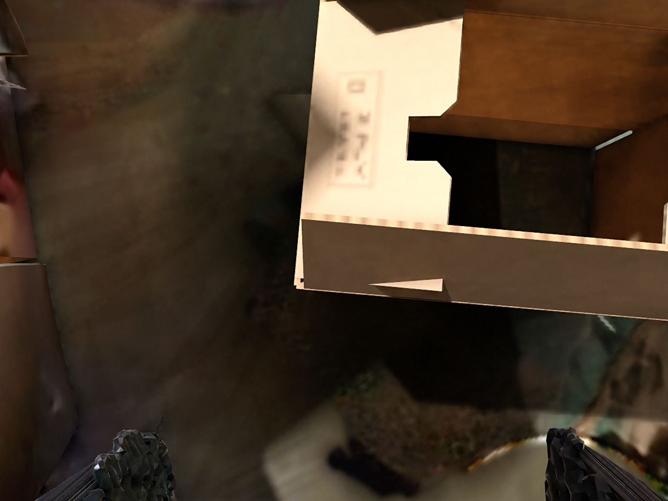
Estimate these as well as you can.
Input: Tell me how the hand must move, in its own frame, to be at the point at column 492, row 17. Give it in cm.
Output: Move 7.0 centimetres to the right, 5.5 centimetres up and 25.3 centimetres forward.
Input: If the end effector travels 52 centimetres straight along where it's pointed, does it stop short of the point at column 24, row 448? (Y/N)
Output: N
Input: Tell me whether the point at column 24, row 448 is left or right of the end effector.
Output: Confirmed: left.
